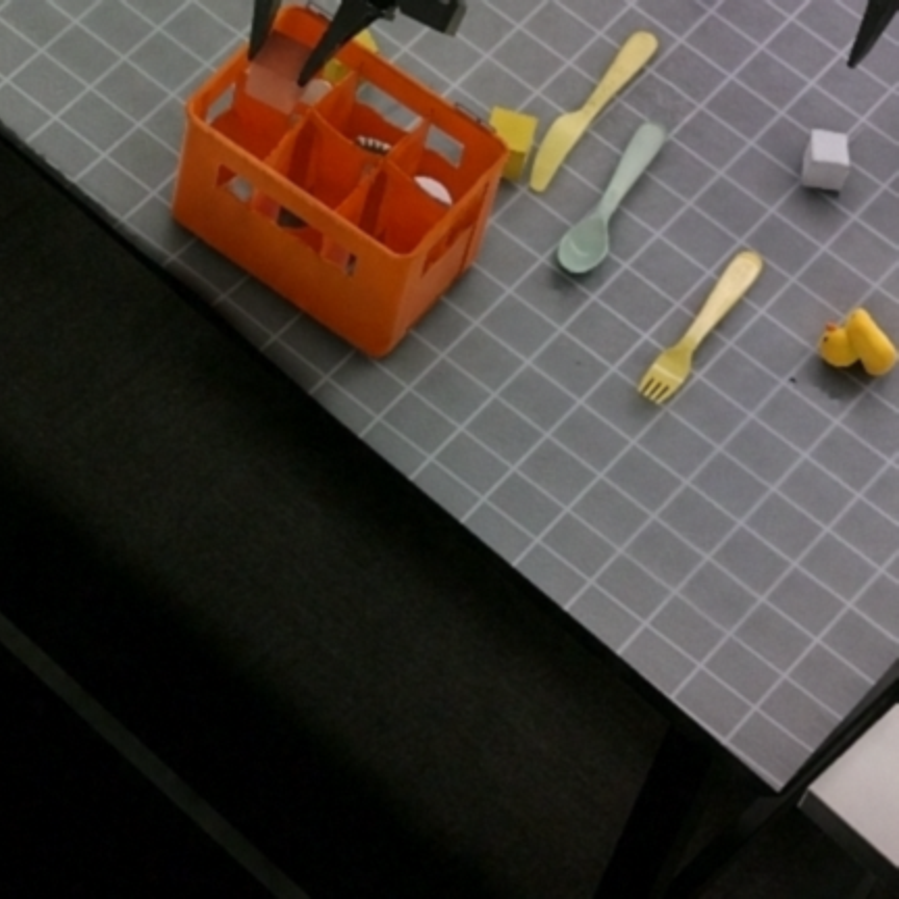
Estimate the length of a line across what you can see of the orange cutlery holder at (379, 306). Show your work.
Real span ≈ 23.7 cm
Edges: (204, 83), (468, 267)
Apparent span = √((468 − 204)² + (267 − 83)²) = 322 px
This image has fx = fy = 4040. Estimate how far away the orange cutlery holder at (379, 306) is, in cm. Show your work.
Distance = focal length × real span ÷ apparent span = 4040 × 23.7 ÷ 322 = 297.4 cm
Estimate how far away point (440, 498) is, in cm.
279.7
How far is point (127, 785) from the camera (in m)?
3.444
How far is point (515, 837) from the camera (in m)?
3.483
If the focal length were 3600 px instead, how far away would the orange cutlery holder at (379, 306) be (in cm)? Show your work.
Distance = focal length × real span ÷ apparent span = 3600 × 23.7 ÷ 322 = 265.0 cm
